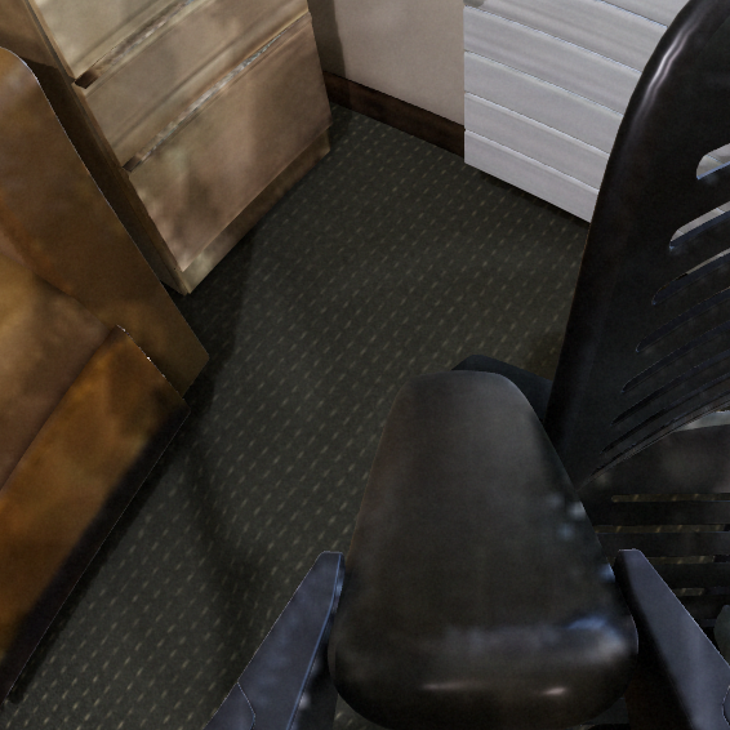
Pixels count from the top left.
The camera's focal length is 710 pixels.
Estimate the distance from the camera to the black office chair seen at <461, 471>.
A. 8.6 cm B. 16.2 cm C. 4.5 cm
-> B
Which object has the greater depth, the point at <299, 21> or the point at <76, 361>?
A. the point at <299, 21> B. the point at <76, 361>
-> A
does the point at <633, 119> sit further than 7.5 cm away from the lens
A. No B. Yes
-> B
